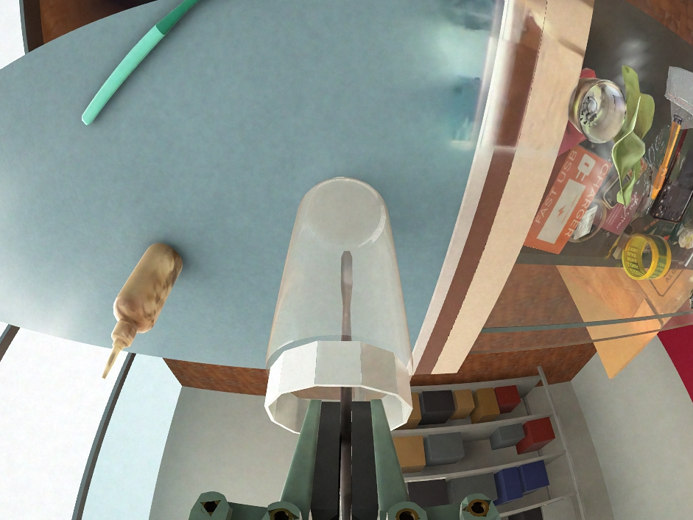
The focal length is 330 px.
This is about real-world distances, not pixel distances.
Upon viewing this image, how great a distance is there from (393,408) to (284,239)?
0.535ft

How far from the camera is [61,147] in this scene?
19.4 cm

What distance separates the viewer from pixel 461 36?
0.518ft

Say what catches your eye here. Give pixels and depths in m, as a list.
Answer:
- dropper bottle (149, 300): 0.218 m
- clear plastic jar (329, 282): 0.139 m
- green cloth (641, 112): 0.177 m
- translucent plastic zip bag (685, 108): 0.161 m
- small cup (610, 99): 0.172 m
- black phone back housing (669, 197): 0.232 m

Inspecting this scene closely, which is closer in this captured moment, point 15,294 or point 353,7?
point 353,7

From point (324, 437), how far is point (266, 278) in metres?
0.201

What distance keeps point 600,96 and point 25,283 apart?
682 mm

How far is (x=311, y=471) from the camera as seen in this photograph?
8.6 cm

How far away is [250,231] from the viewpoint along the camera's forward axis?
0.833 ft

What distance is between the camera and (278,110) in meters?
0.192

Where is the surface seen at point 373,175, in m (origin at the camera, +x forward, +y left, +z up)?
(0.223, -0.018, 0.059)

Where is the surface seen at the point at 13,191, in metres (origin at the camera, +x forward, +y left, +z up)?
(0.214, 0.356, 0.073)

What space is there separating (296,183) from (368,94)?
0.080m

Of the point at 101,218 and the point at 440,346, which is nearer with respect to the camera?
the point at 101,218

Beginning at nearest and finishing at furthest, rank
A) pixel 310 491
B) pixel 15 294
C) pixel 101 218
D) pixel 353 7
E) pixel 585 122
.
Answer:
pixel 310 491
pixel 353 7
pixel 585 122
pixel 101 218
pixel 15 294

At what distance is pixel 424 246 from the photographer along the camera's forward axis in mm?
263

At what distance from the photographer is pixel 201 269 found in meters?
0.281

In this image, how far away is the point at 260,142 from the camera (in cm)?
20.6
